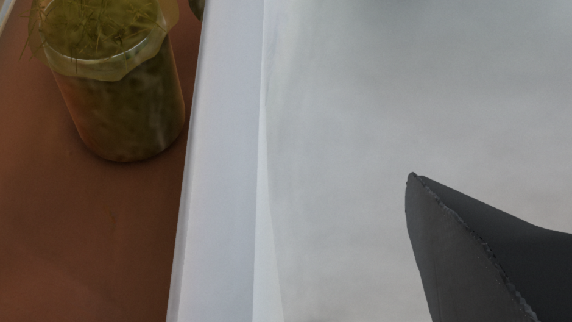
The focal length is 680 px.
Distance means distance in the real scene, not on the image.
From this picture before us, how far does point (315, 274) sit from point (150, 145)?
0.643 ft

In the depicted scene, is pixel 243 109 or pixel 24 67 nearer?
pixel 243 109

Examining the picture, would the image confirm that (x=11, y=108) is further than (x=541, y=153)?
Yes

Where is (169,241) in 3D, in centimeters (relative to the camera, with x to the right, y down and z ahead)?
(-8.3, 5.7, 48.1)

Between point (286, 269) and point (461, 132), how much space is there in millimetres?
129

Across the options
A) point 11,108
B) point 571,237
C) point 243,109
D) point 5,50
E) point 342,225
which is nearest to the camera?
point 571,237

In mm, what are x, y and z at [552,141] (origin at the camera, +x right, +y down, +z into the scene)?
(106, -8, 272)

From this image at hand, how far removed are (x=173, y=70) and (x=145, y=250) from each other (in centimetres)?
13.0

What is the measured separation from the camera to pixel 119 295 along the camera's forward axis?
45.8 cm

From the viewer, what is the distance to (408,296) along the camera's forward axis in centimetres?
39.0

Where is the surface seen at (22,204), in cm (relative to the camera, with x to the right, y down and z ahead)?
(-19.6, 3.2, 50.2)

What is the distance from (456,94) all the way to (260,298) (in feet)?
0.454

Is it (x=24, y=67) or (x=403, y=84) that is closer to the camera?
(x=403, y=84)

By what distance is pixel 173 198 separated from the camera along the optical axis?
50.2 centimetres

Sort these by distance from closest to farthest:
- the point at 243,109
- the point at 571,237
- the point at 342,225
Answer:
the point at 571,237, the point at 243,109, the point at 342,225

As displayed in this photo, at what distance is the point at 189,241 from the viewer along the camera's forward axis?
133mm

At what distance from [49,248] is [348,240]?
9.65 inches

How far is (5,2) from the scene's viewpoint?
2.264ft

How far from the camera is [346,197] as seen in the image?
0.308 meters

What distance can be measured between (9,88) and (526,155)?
0.445 meters

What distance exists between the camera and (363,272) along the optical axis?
366 mm

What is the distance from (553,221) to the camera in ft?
1.052

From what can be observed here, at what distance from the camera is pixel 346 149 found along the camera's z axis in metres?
0.277
